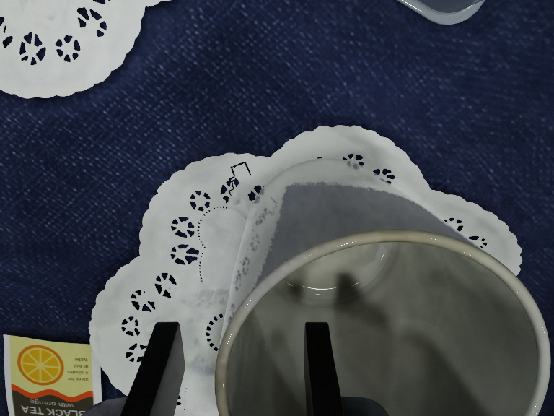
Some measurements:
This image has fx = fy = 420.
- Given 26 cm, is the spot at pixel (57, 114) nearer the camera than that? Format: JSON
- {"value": true}
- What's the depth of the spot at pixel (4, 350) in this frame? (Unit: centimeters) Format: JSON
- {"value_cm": 24}
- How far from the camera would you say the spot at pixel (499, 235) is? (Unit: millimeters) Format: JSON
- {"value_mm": 219}
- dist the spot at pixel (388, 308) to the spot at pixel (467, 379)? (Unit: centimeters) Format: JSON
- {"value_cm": 6}
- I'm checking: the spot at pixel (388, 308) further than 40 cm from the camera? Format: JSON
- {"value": false}
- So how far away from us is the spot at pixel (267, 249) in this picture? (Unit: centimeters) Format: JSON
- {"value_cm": 12}
